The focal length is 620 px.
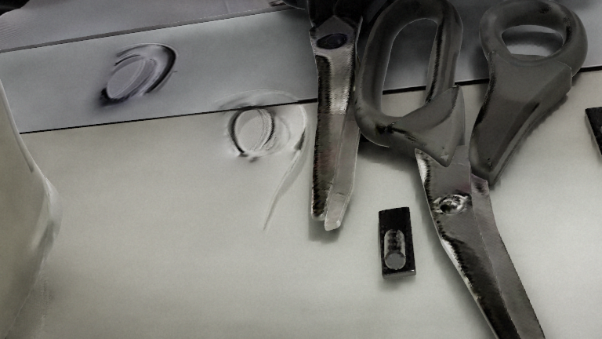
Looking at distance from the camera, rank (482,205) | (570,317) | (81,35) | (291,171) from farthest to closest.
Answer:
1. (81,35)
2. (291,171)
3. (482,205)
4. (570,317)

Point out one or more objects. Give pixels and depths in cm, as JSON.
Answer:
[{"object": "large grey scissors", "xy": [466, 199], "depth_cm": 18.0}]

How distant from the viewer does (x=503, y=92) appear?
7.97 inches

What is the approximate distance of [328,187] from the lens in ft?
0.637

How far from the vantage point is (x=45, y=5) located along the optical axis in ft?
2.444

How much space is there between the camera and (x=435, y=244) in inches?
7.08

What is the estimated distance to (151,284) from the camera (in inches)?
7.66

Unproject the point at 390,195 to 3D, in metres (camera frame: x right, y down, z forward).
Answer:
(0.029, 0.008, 0.198)

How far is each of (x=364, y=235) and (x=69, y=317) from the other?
9.5 centimetres

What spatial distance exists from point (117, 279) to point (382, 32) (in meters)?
0.136

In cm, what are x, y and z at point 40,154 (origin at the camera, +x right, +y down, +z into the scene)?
(-11.1, -0.6, 26.4)

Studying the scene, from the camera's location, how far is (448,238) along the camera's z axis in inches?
6.73

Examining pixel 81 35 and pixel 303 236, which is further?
pixel 81 35

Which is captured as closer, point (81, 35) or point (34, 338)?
point (34, 338)

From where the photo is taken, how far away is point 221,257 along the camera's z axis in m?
0.196

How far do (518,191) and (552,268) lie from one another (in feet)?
0.097

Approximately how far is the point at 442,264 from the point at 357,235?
2.8cm

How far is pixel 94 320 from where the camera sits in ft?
0.621
